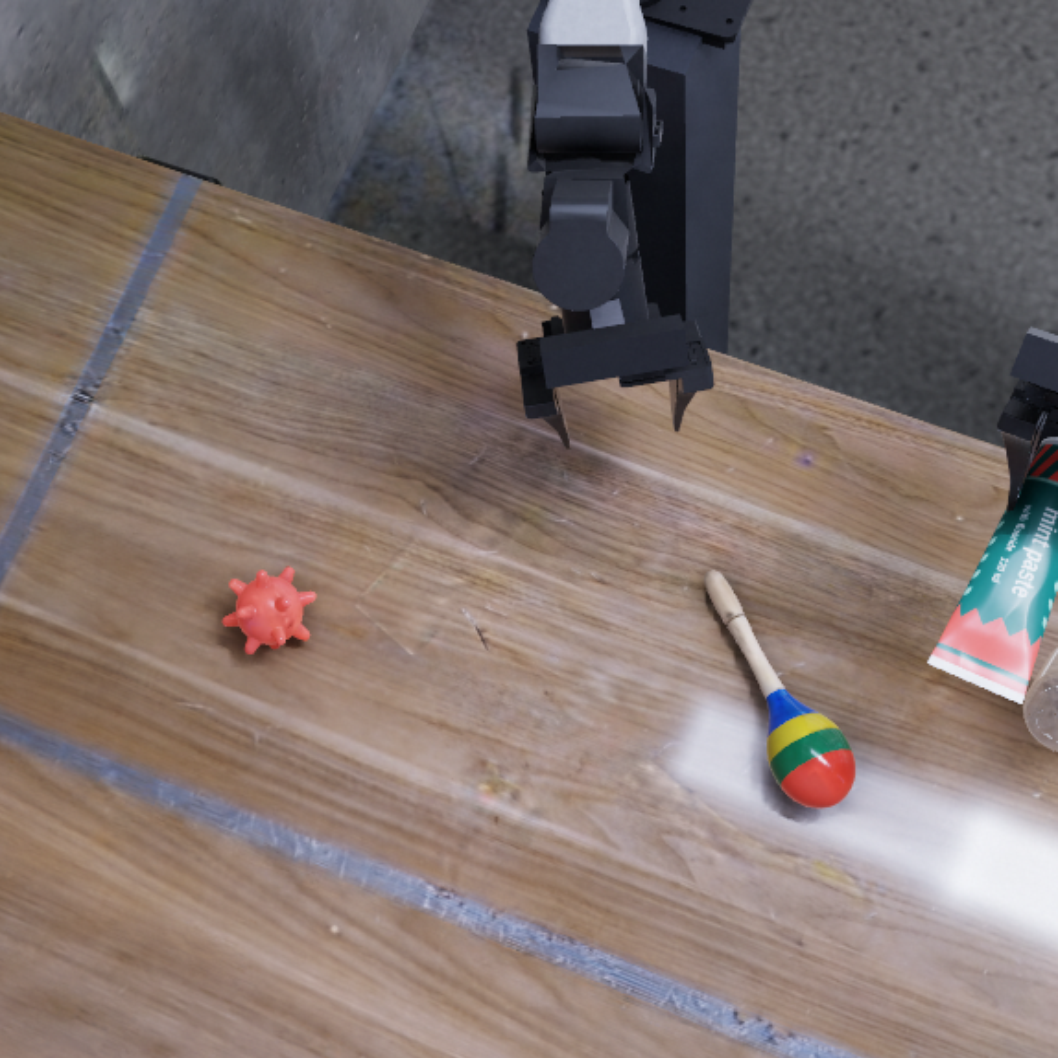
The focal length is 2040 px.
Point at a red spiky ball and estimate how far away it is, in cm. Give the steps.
Location: (266, 623)
Edges: (223, 618), (314, 599)
Apparent size = √((314 - 223)² + (618 - 599)²) = 93 px
Real size ≈ 7.1 cm
Depth = focal length × real size / apparent size = 2040 × 7.1 / 93 = 155.7 cm
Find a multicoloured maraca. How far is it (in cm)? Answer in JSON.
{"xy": [821, 747], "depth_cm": 140.9}
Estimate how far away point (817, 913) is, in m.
1.43
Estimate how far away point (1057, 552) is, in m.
1.25
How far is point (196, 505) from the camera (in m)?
1.61
